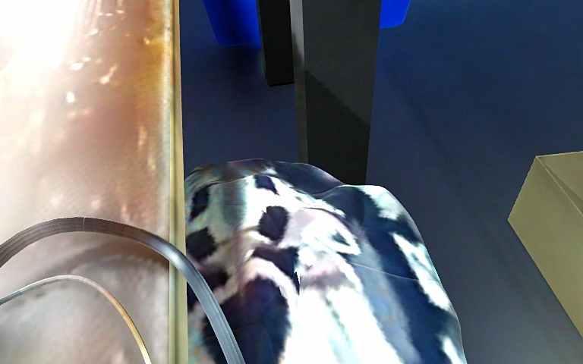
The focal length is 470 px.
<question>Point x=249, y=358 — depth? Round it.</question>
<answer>The scene depth at point x=249, y=358 is 0.41 m.</answer>
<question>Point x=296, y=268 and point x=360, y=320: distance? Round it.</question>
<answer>Going straight from point x=296, y=268 to point x=360, y=320 covers 0.08 m.</answer>
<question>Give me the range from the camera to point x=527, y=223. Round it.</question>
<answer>In camera coordinates, point x=527, y=223 has a depth of 1.19 m.</answer>
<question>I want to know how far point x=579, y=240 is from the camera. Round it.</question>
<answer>Point x=579, y=240 has a depth from the camera of 1.01 m.</answer>
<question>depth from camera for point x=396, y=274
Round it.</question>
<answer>The range from the camera to point x=396, y=274 is 0.50 m.</answer>
